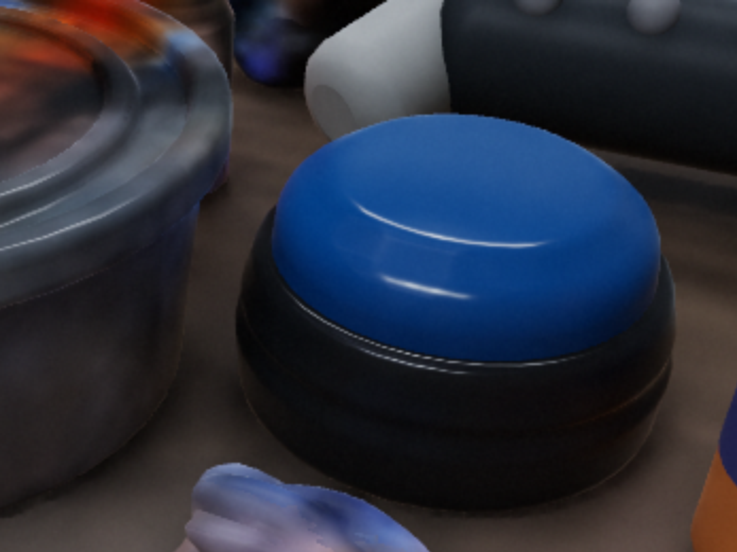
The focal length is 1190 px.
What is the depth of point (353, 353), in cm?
20.8
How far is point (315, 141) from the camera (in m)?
0.341
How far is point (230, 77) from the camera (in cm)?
29.9
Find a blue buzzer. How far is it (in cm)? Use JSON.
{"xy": [440, 383], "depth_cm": 20.4}
